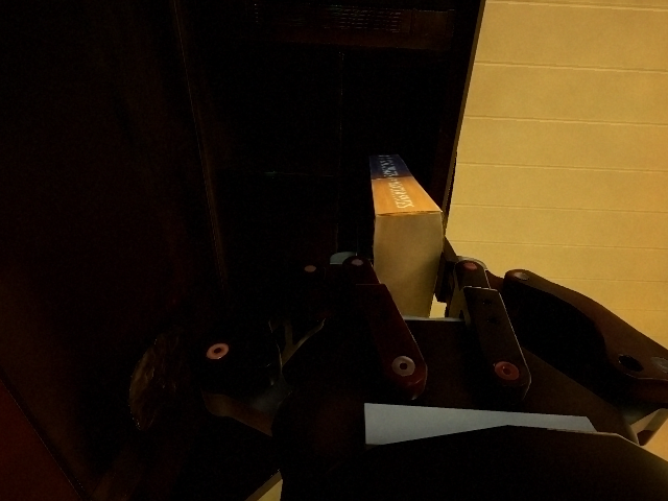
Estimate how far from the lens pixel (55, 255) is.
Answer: 17.8 cm.
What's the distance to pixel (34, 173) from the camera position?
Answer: 16.5 cm.
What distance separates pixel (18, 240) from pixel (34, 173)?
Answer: 3.3 cm.
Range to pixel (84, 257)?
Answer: 19.6 cm.
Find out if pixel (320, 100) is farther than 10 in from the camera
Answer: Yes.
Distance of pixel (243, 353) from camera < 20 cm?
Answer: Yes.
